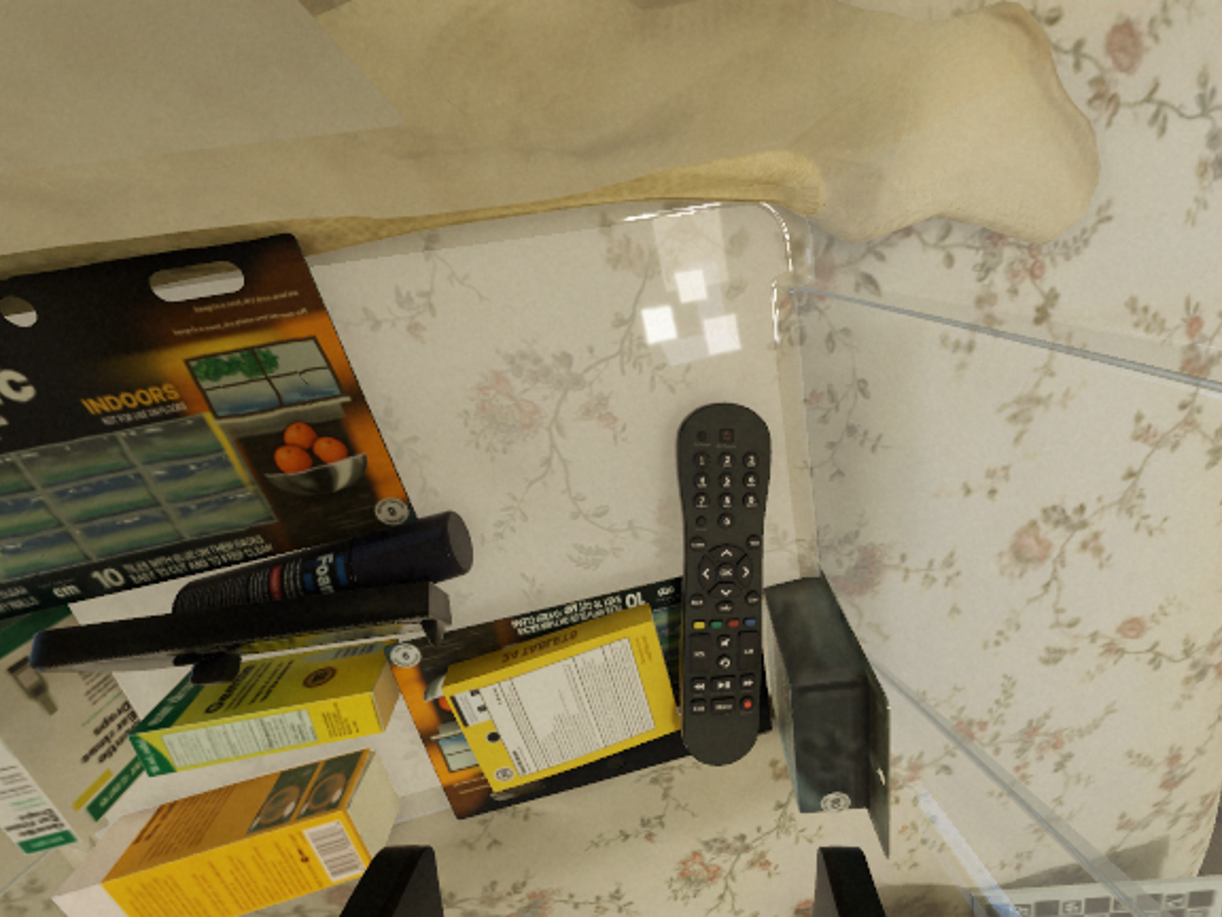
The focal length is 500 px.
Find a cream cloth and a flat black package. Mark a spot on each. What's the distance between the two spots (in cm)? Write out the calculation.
Cream cloth: at (777, 172), depth ≈ 21.3 cm
Flat black package: at (283, 453), depth ≈ 22.1 cm
Gap across the image ≈ 24.6 cm
Depth gap = 22.1 − 21.3 = 0.8 cm
Distance = √(gap across the image² + depth gap²) = √(24.6² + 0.8²) = 24.6 cm
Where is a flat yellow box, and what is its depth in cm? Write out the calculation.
Position in the image: (531, 722)
Opposite edges: (462, 732), (665, 666)
Apparent span = √((665 − 462)² + (732 − 666)²) = 213 px
Real span ≈ 11.1 cm
Distance from the camera = focal length × real span ÷ apparent span = 500 × 11.1 ÷ 213 = 26.1 cm
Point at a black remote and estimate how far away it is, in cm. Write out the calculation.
Position in the image: (716, 648)
Opposite edges: (723, 401), (723, 766)
Apparent span = 766 − 401 = 365 px
Real span ≈ 19.4 cm
Distance from the camera = focal length × real span ÷ apparent span = 500 × 19.4 ÷ 365 = 26.6 cm
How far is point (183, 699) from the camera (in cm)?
24.3
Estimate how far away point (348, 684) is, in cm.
24.8
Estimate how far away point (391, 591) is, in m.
0.230
